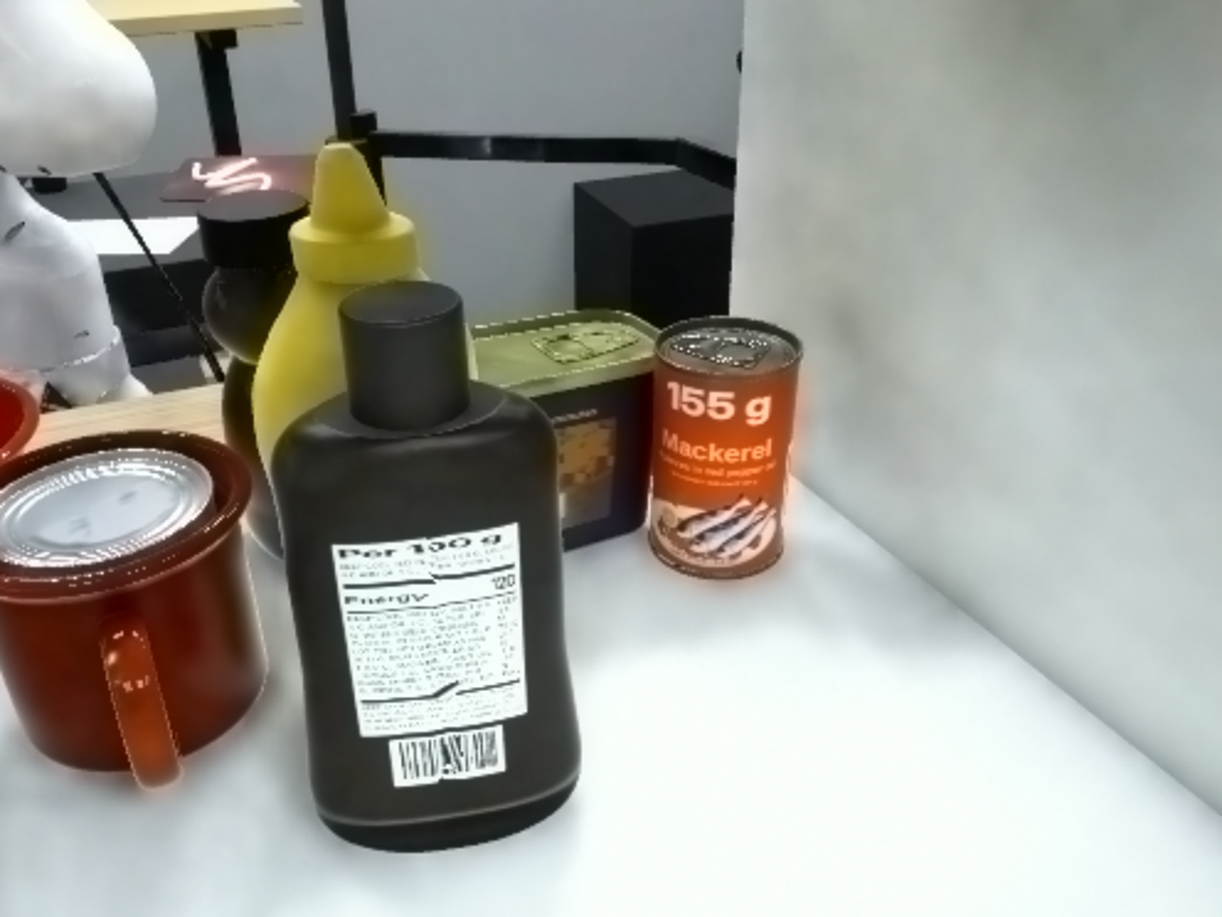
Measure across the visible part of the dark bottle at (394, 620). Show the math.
Actual span: about 6.8 cm
Edge pixels: (296, 630), (564, 605)
Span in the image = sqrt((564 - 296)^2 + (630 - 605)^2) = 269 px
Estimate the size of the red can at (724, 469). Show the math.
Actual span: about 10.0 cm
Edge pixels: (722, 579), (728, 315)
Span in the image = sqrt((728 - 722)^2 + (579 - 315)^2) = 264 px
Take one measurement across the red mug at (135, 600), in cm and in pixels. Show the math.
Actual span: about 11.2 cm
Edge pixels: (53, 444), (211, 743)
Span in the image = sqrt((211 - 53)^2 + (743 - 444)^2) = 338 px
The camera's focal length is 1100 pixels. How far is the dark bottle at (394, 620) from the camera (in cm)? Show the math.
Depth = focal length * actual span / span in the image = 1100 * 6.8 / 269 = 27.8 cm
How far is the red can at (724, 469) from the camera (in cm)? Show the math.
Depth = focal length * actual span / span in the image = 1100 * 10.0 / 264 = 41.7 cm
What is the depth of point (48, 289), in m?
0.84
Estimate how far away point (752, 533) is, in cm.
40.9
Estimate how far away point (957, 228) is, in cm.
35.5
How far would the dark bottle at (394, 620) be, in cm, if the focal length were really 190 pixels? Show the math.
Depth = focal length * actual span / span in the image = 190 * 6.8 / 269 = 4.8 cm
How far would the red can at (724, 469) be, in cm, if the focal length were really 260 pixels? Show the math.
Depth = focal length * actual span / span in the image = 260 * 10.0 / 264 = 9.8 cm
